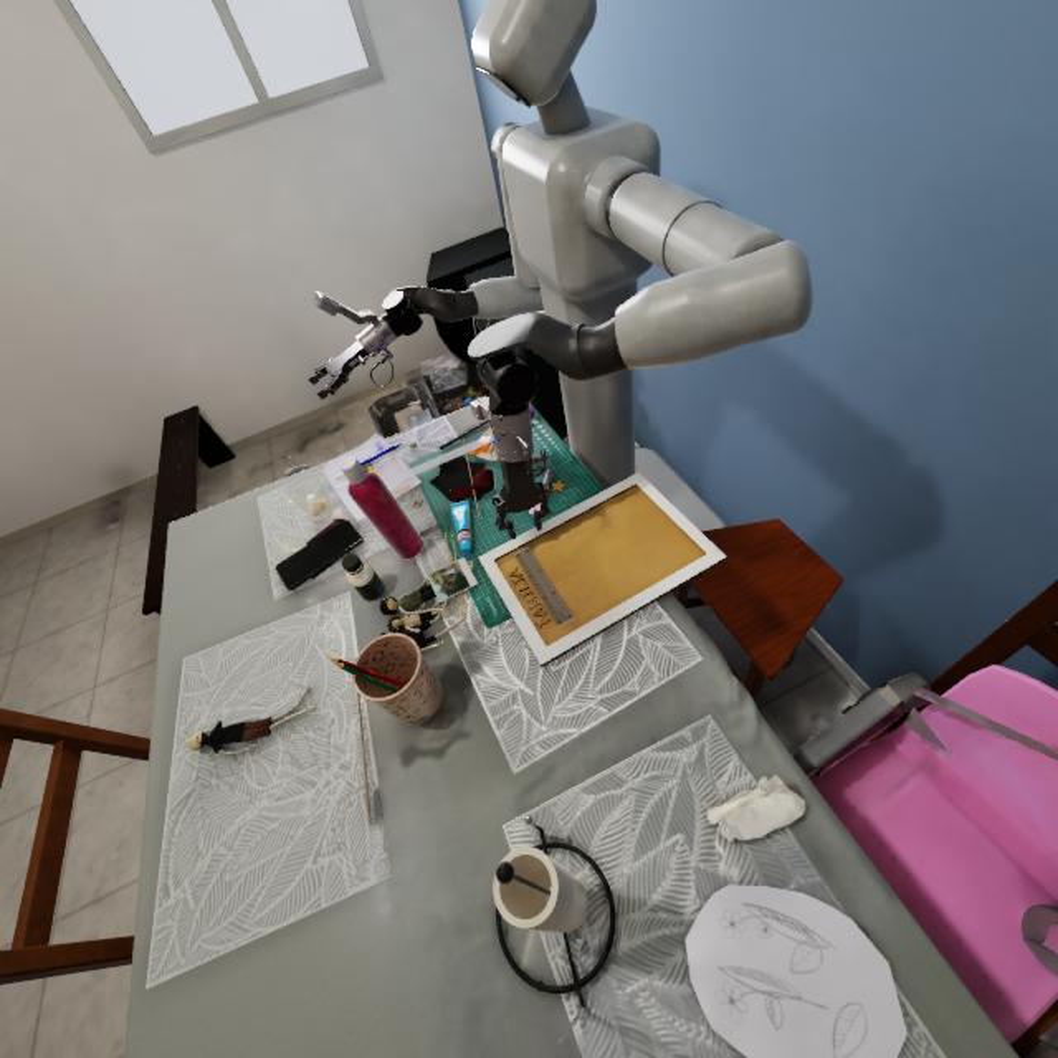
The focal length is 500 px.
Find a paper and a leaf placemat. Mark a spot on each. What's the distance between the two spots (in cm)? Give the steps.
Paper: at (777, 971), depth ≈ 49.9 cm
Leaf placemat: at (283, 858), depth ≈ 64.8 cm
Difference in the image plane ≈ 56.2 cm
Depth difference = 64.8 − 49.9 = 14.9 cm
Distance = √(difference in the image plane² + depth difference²) = √(56.2² + 14.9²) = 58.1 cm
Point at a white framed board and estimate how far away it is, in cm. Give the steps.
Pixel: (614, 551)
Edge pixels: (509, 612), (680, 513)
Size in the image = √((680 − 509)² + (612 − 513)²) = 198 px
Real size ≈ 33.6 cm
Depth = focal length × real size ÷ size in the image = 500 × 33.6 ÷ 198 = 84.8 cm
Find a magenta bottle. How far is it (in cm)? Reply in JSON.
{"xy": [372, 491], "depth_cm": 78.1}
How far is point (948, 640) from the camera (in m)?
1.030
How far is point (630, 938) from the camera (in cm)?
53.8
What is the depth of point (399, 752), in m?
0.706
